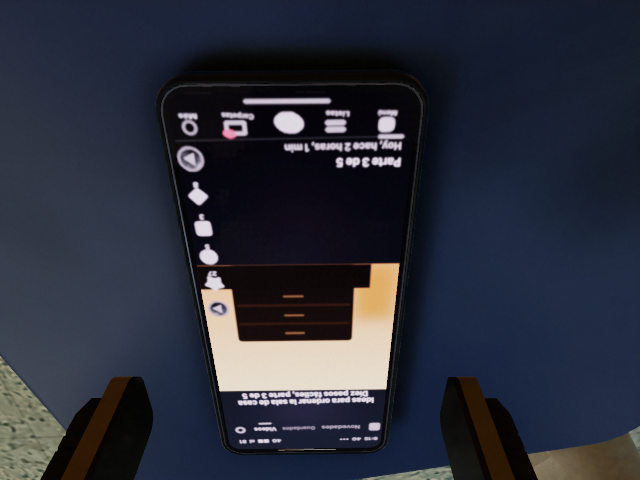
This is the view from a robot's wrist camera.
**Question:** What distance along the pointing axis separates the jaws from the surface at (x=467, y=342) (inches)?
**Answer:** 1.7 in or so.

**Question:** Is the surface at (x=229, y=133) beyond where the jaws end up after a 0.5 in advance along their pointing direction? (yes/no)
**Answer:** yes

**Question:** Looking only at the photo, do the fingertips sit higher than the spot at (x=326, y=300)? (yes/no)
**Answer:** No.

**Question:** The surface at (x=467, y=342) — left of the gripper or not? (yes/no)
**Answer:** no

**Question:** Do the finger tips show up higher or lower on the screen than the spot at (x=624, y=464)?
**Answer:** In the 2D image, the finger tips appear higher than the spot at (x=624, y=464).

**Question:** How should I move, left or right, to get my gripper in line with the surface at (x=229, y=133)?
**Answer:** Left, judging by the image.

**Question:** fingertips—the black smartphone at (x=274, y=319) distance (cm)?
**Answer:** Estimated at 3.4 cm.

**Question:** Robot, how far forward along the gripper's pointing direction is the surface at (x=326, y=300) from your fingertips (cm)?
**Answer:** Still 3.2 cm.

